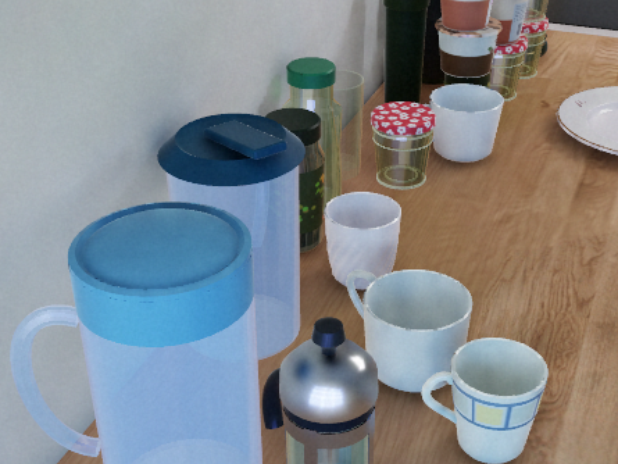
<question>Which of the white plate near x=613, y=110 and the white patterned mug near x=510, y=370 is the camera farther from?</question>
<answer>The white plate</answer>
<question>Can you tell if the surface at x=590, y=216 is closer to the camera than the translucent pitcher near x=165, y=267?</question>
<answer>No</answer>
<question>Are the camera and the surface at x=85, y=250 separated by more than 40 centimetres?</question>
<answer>Yes</answer>
